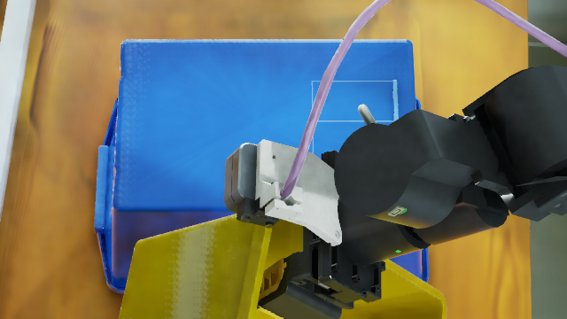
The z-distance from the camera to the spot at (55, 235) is 1.63 m.
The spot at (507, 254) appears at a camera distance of 1.62 m.
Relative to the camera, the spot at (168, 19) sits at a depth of 1.75 m.
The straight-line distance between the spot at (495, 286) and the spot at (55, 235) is 0.44 m.
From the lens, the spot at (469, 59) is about 1.73 m away.
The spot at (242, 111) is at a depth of 1.53 m.
